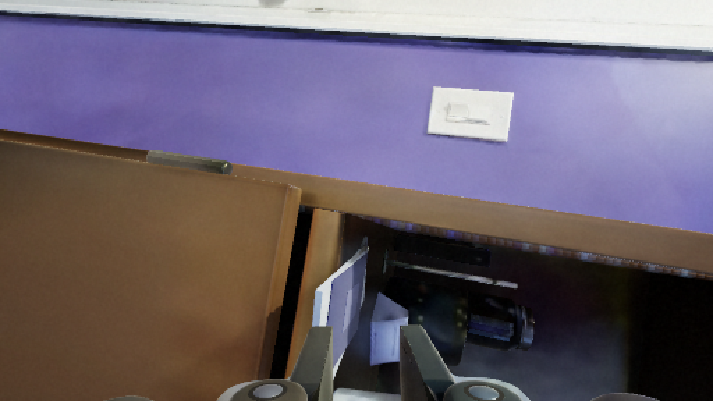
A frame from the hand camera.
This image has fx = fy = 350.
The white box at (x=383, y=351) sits 37.7 cm from the camera.
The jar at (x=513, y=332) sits 41.3 cm from the camera.
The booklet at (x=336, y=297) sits 14.9 cm from the camera.
